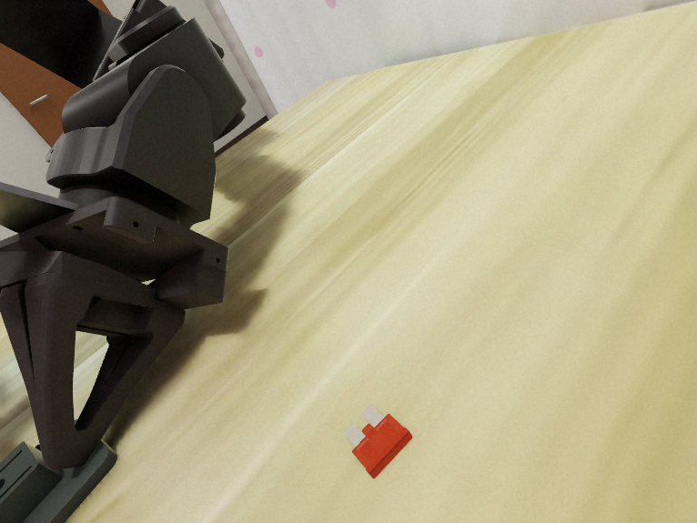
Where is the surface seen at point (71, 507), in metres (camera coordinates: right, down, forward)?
(-0.113, 0.100, 0.164)

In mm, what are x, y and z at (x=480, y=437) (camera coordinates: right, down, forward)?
(40, 53, 121)

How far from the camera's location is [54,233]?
0.178 m

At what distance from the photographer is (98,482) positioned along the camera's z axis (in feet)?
0.563

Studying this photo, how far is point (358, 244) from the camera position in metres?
0.230

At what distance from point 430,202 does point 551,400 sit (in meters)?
0.135

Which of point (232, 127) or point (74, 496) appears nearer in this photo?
point (74, 496)

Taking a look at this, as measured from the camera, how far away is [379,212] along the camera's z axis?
24.7 centimetres

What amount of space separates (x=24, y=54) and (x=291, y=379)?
0.461 meters

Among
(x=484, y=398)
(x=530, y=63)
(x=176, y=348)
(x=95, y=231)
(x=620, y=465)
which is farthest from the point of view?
(x=530, y=63)

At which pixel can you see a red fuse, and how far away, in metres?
(384, 448), 0.126 metres

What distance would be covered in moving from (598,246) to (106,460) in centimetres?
22.3

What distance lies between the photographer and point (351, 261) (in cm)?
22.0

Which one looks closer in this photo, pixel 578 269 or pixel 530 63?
pixel 578 269

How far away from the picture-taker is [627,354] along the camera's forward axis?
12.2 centimetres

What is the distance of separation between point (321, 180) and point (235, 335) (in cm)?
15.6

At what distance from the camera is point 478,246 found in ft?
0.612

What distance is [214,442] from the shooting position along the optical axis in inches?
6.42
